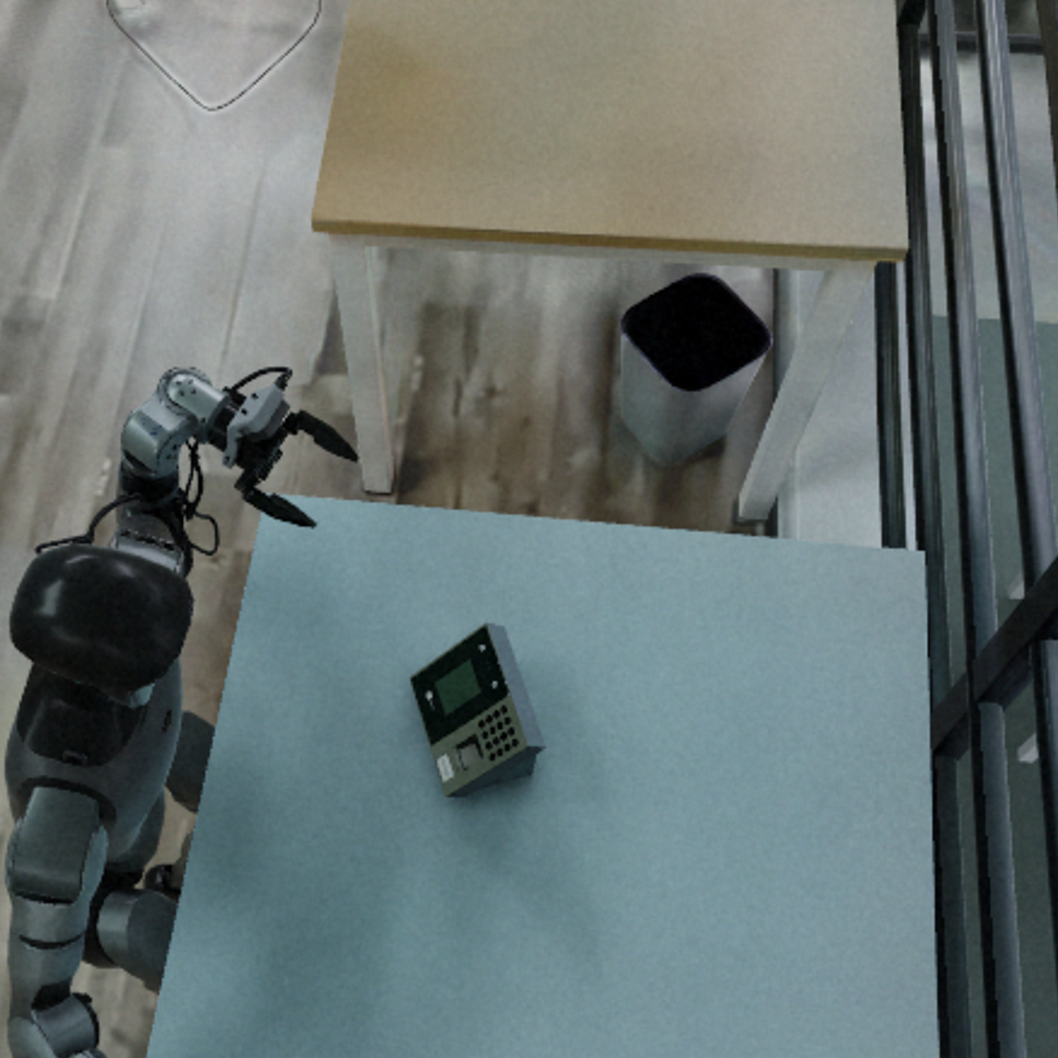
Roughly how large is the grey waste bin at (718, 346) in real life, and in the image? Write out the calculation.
Actual size ≈ 31.0 cm
Edge pixels: (624, 422), (745, 301)
Size in pixels = √((745 - 624)² + (422 - 301)²) = 171 px
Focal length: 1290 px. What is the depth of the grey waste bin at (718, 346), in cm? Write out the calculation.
Depth = focal length · actual size / size in pixels = 1290 · 31.0 / 171 = 233.9 cm
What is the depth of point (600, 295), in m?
2.662
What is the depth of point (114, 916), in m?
1.472
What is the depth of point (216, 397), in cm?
130.0
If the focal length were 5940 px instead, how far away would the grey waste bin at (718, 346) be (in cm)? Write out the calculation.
Depth = focal length · actual size / size in pixels = 5940 · 31.0 / 171 = 1076.8 cm
